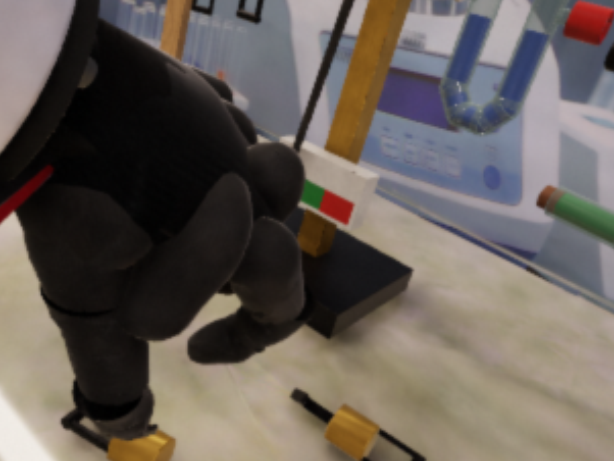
The photo places the wooden stand near column 329, row 192 at a depth of 0.392 metres.
The point at column 96, row 266 appears at a camera distance of 0.146 metres.
Out of the point at column 1, row 394 and the point at column 478, row 386, closest to the camera is the point at column 1, row 394.
Measured from the camera, the point at column 596, row 423 is 0.377 metres away.
The z-distance from the camera to the point at column 190, row 351 is 0.247 metres.
